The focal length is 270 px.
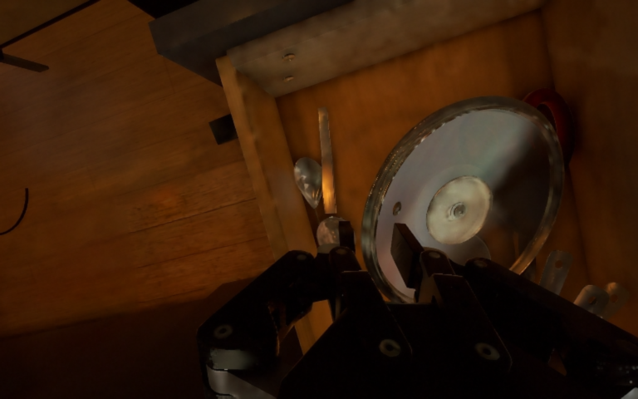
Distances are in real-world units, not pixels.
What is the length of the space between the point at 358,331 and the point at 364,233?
10.7 cm

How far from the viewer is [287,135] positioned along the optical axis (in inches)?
10.89

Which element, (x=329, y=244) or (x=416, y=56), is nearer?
(x=329, y=244)

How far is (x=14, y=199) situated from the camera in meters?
1.084

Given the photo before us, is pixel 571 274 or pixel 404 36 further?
pixel 571 274

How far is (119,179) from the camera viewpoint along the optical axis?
1000 mm

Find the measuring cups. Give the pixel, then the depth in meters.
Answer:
[598, 304], 0.204 meters

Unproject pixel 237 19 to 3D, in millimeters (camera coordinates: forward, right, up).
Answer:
(158, -48, 105)

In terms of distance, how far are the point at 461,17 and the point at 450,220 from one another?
0.510 feet

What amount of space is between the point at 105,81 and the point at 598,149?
4.164 ft

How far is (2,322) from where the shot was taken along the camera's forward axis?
119.0cm

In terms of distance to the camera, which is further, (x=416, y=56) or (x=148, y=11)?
(x=416, y=56)

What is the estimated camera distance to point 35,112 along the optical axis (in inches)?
39.83

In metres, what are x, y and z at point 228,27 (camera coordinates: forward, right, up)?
(0.161, -0.054, 0.102)

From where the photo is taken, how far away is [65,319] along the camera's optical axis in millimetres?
1135

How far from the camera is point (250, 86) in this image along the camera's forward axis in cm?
21.0

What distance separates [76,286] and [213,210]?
695 millimetres

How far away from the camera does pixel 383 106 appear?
25.9 centimetres
